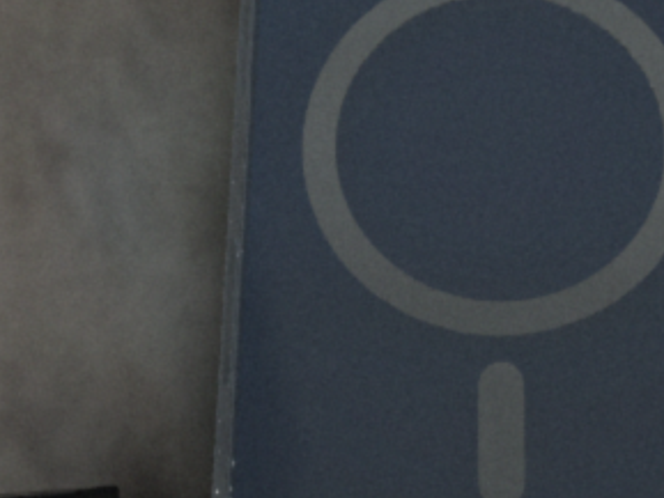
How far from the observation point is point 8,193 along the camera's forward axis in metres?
0.219

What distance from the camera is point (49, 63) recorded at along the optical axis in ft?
0.737

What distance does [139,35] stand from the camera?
0.225 meters

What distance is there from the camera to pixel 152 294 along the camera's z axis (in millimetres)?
212

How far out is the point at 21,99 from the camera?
22.3 cm

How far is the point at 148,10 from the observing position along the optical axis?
22.6cm

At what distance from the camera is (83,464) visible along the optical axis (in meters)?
0.206
